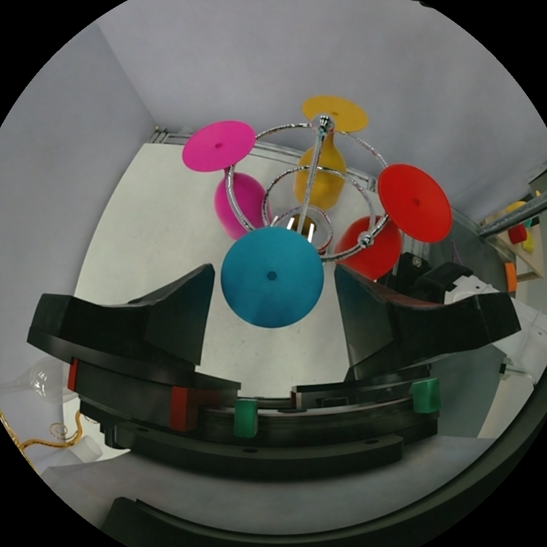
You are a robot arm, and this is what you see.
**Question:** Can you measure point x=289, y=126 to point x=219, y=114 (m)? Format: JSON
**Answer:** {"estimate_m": 0.387}

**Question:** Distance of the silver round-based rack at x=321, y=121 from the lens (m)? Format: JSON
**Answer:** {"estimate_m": 0.096}

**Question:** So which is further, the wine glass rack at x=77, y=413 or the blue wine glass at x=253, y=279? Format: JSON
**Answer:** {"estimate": "wine glass rack"}

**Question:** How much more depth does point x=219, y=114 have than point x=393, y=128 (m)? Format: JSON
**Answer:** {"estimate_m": 0.113}

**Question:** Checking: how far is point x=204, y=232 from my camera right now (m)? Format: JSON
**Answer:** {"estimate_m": 0.419}

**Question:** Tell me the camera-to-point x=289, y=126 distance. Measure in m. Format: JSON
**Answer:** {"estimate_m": 0.185}

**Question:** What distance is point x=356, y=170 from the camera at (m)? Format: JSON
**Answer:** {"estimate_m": 0.484}

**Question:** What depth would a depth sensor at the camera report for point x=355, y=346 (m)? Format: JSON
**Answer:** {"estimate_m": 0.110}

